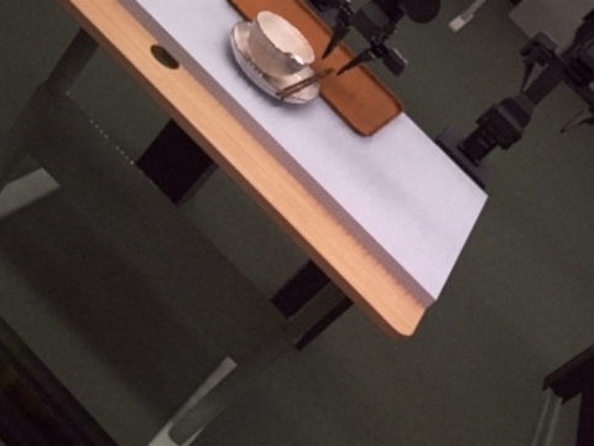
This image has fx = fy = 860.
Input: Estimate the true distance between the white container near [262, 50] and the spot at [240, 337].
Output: 0.50 metres.
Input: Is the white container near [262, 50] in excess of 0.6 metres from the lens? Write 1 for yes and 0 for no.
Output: 1
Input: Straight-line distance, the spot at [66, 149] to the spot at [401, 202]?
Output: 0.59 metres.
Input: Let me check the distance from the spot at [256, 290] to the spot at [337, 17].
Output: 0.48 metres.
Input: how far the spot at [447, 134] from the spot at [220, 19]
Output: 0.60 metres.
